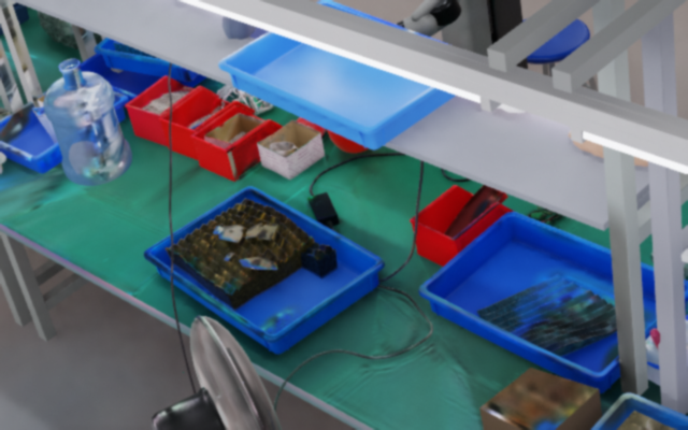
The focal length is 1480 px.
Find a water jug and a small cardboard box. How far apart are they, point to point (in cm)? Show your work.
Water jug: at (91, 135), depth ≈ 433.4 cm
Small cardboard box: at (312, 154), depth ≈ 431.2 cm
Difference in the image plane ≈ 64.7 cm
Depth difference = 433.4 − 431.2 = 2.2 cm
Straight-line distance = √(difference in the image plane² + depth difference²) = √(64.7² + 2.2²) = 64.7 cm
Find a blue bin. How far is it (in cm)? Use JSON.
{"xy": [281, 305], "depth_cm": 382.9}
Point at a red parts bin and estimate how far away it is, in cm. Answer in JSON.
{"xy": [148, 129], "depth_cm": 455.0}
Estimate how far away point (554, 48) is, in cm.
519.4
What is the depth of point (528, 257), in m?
3.818
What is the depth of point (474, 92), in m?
2.667
